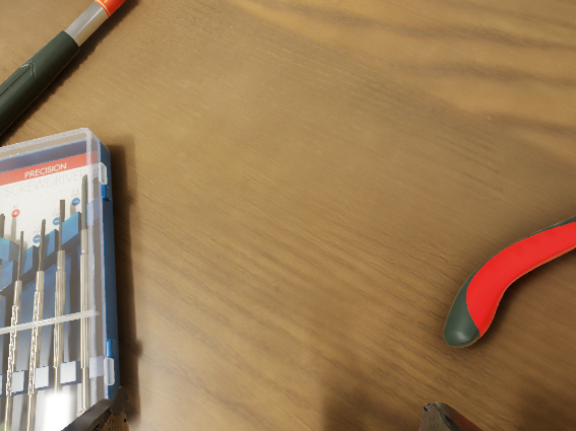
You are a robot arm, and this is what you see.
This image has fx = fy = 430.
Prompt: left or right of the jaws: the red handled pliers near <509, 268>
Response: Hmm, right.

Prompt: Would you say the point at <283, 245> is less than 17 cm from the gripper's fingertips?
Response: yes

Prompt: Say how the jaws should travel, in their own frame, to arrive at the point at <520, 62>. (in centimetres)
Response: To get to the point at <520, 62>: 11.1 cm to the right, 7.0 cm up and 14.0 cm forward.

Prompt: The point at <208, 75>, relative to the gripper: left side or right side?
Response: Left, judging by the image.

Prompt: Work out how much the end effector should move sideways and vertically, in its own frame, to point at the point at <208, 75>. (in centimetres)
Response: The in-plane displacement from the gripper axis to the point at <208, 75> amounts to 3.0 cm to the left and 6.4 cm up.

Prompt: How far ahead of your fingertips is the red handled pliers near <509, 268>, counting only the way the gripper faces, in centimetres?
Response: 6.3 cm more.

